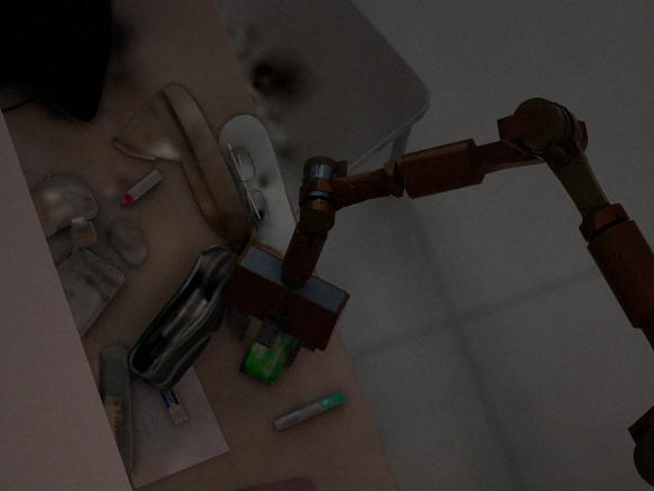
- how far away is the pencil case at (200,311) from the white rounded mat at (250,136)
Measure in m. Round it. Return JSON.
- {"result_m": 0.3}
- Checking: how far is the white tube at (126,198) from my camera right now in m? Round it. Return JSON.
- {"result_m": 3.1}
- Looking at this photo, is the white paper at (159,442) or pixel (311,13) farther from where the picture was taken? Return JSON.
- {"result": "pixel (311,13)"}
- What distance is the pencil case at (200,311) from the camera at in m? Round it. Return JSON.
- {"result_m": 3.0}
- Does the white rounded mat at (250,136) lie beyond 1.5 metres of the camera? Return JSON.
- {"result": true}
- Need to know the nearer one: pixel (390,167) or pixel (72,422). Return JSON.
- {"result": "pixel (72,422)"}
